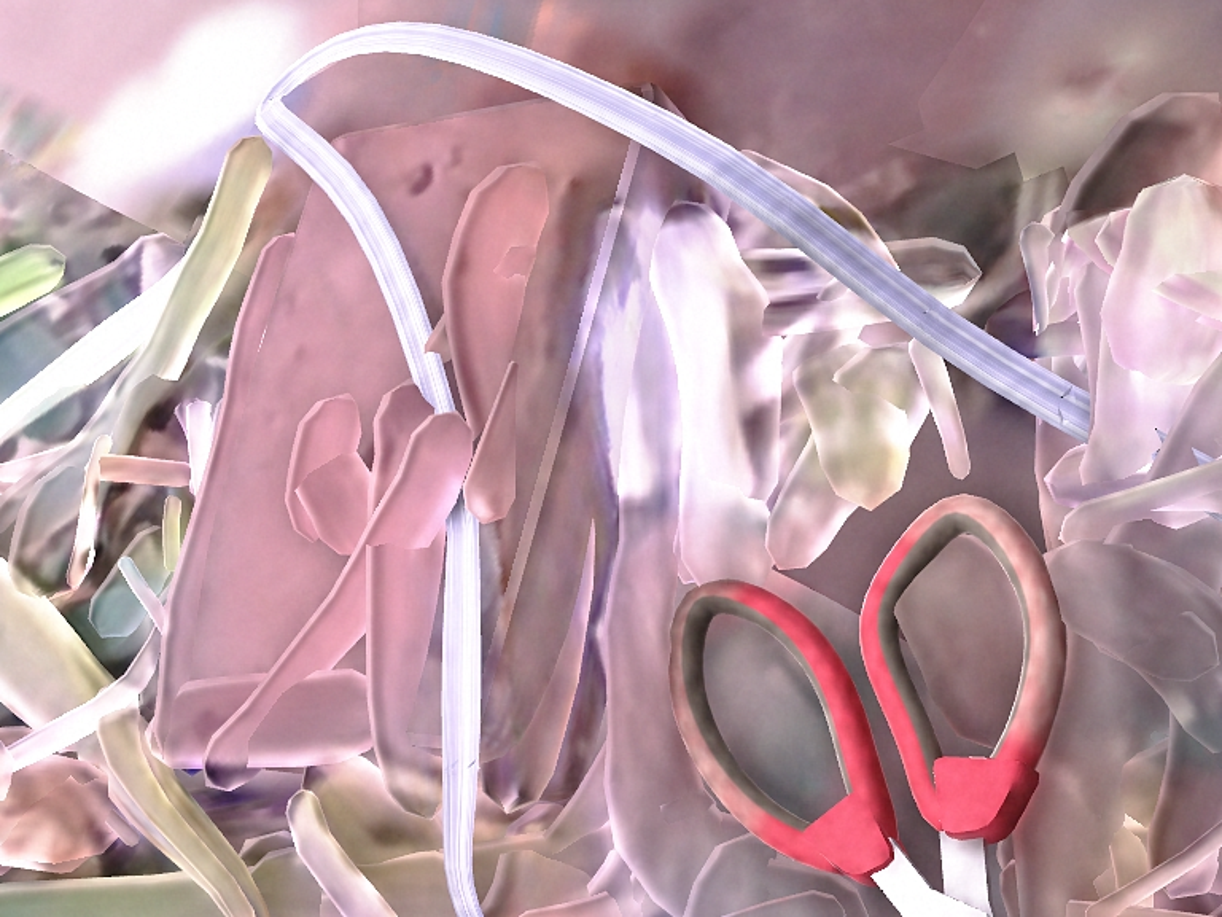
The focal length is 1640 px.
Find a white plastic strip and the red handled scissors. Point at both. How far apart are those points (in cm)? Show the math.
White plastic strip: pixel (732, 182), depth ≈ 42.2 cm
Red handled scissors: pixel (860, 841), depth ≈ 36.4 cm
Difference across the image ≈ 15.8 cm
Depth difference = 42.2 - 36.4 = 5.8 cm
Distance = sqrt(difference across the image^2 + depth difference^2) = sqrt(15.8^2 + 5.8^2) = 16.8 cm
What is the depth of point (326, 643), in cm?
41.9
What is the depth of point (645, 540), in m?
0.43
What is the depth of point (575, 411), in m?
0.42
